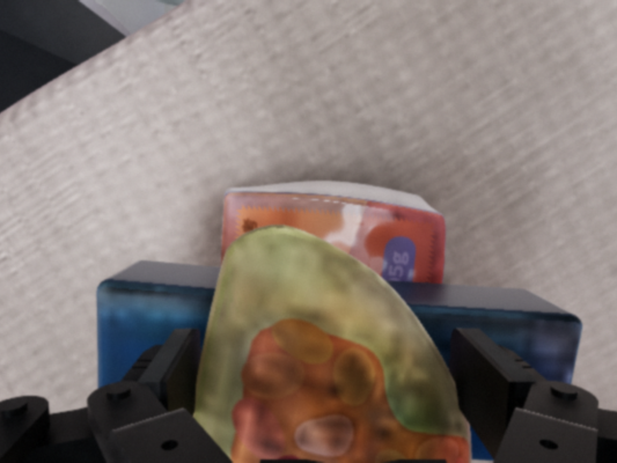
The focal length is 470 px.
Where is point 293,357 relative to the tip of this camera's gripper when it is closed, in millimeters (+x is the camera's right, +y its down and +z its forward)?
(-9, -5, -21)

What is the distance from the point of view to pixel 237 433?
0.125m

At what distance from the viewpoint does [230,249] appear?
12.8 centimetres

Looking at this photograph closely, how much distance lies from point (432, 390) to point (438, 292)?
0.052 metres

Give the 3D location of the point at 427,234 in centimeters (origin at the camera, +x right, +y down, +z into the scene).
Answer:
(4.8, 0.1, 19.1)

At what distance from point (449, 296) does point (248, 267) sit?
8.2cm

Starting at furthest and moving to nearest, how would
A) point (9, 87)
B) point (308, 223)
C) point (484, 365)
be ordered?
point (9, 87) > point (308, 223) > point (484, 365)

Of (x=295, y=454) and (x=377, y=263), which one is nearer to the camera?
(x=295, y=454)

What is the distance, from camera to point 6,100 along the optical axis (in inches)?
18.10

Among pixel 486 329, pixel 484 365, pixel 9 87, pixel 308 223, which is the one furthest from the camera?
pixel 9 87

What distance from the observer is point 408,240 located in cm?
19.1

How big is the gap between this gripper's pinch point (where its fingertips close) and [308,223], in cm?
6.1

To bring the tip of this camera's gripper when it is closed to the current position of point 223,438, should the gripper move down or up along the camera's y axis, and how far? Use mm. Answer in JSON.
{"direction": "down", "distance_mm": 18}

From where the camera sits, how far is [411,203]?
209 mm

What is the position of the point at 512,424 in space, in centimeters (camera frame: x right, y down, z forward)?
(3.3, 3.1, 7.7)

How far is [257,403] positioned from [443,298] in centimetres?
7.9

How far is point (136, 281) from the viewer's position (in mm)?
153

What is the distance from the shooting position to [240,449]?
0.409 feet

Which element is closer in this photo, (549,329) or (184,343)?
(184,343)

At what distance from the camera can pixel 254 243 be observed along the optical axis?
0.416ft

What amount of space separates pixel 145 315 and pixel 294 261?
6.0cm

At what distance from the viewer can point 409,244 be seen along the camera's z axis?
191mm

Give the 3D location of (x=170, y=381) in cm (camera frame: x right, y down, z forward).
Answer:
(-3.1, 3.4, 10.5)

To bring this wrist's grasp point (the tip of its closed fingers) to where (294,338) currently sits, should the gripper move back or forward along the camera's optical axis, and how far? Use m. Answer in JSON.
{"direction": "back", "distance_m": 0.021}

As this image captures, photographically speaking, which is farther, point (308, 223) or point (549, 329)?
point (308, 223)

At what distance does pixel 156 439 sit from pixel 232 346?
2.17 inches

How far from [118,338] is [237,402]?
53 mm
